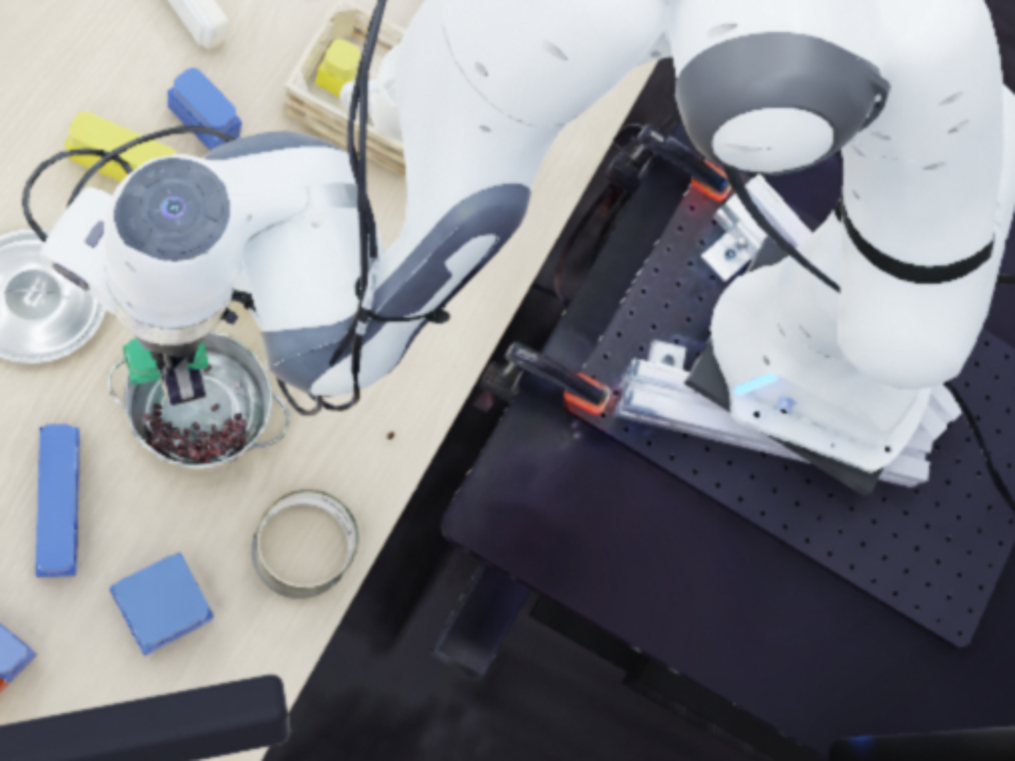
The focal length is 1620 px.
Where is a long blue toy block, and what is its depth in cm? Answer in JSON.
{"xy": [62, 438], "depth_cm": 136.6}
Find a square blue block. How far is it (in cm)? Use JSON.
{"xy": [166, 592], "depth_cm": 134.4}
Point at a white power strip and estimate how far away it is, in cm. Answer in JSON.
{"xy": [198, 18], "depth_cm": 148.6}
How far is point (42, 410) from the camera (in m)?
1.40
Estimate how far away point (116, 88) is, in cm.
149.2
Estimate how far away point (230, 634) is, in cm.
140.8
